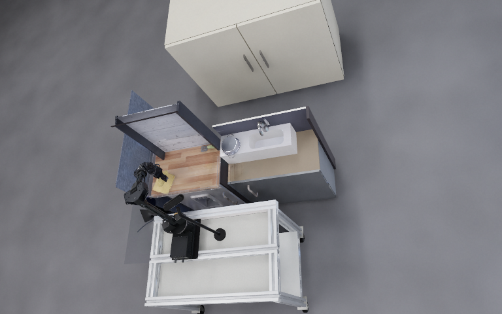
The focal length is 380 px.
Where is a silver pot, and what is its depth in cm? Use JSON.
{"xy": [232, 142], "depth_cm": 191.6}
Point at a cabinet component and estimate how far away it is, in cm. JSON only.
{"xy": [298, 185], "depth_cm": 200.5}
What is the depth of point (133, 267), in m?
2.527
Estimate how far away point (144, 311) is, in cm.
236.7
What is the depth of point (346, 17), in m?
2.659
